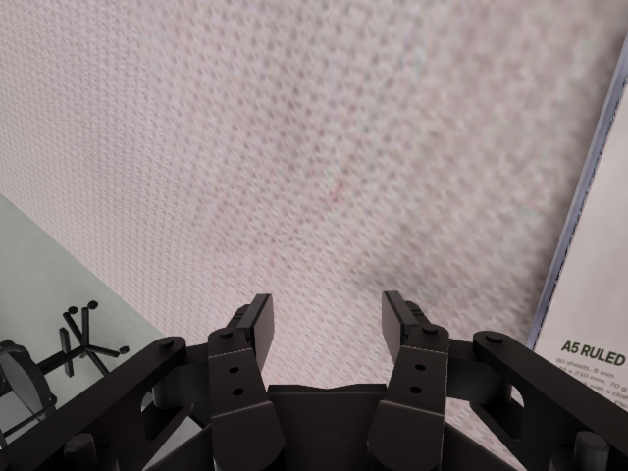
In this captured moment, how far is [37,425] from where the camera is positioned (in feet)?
0.238

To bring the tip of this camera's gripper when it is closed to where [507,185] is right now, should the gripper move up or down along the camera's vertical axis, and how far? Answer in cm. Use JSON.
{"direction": "up", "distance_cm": 5.8}

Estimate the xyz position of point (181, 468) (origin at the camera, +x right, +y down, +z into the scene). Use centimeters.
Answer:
(-2.5, 4.4, 6.1)

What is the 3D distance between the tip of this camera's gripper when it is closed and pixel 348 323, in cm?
5.8

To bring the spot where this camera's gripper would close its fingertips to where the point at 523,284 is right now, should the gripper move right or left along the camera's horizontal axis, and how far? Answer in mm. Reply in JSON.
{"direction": "right", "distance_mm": 89}

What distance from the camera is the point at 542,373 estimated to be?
84 mm

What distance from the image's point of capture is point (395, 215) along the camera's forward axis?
16.6 centimetres

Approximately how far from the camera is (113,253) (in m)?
0.326

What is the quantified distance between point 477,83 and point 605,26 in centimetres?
4.0

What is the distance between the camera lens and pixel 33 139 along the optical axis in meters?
0.331

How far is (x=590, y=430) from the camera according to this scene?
0.066m

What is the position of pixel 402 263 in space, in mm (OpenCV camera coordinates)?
(47, 15, 173)

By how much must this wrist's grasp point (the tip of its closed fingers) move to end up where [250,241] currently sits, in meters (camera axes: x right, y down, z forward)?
(-0.050, -0.033, 0.072)

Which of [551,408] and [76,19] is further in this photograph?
[76,19]

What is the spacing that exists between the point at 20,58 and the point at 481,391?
42.7cm

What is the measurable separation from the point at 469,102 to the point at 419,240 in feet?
0.216

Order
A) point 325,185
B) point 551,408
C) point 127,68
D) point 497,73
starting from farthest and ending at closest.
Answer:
point 127,68 → point 325,185 → point 497,73 → point 551,408

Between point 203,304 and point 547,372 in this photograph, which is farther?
point 203,304

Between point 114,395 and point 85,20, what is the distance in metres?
0.273

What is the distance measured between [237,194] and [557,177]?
6.73 inches

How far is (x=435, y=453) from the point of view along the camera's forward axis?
53mm

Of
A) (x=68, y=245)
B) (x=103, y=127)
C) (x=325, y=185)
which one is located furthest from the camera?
(x=68, y=245)

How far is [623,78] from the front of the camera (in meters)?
0.106

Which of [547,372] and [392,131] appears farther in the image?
[392,131]

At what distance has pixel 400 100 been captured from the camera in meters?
0.147

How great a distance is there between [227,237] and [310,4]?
0.151 metres

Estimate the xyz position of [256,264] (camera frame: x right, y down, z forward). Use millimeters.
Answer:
(-40, 20, 228)
